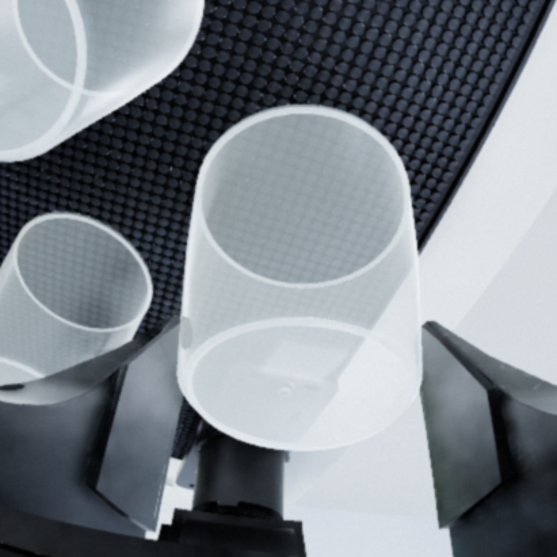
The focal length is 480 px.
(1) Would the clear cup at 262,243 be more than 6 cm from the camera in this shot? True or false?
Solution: True
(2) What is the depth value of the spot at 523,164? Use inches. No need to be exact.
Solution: 9 in
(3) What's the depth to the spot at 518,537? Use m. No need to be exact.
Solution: 0.07 m
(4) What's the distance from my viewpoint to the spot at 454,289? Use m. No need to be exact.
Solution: 0.28 m
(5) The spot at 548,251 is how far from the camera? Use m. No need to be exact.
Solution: 1.24 m
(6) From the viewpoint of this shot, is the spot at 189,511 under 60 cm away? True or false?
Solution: True
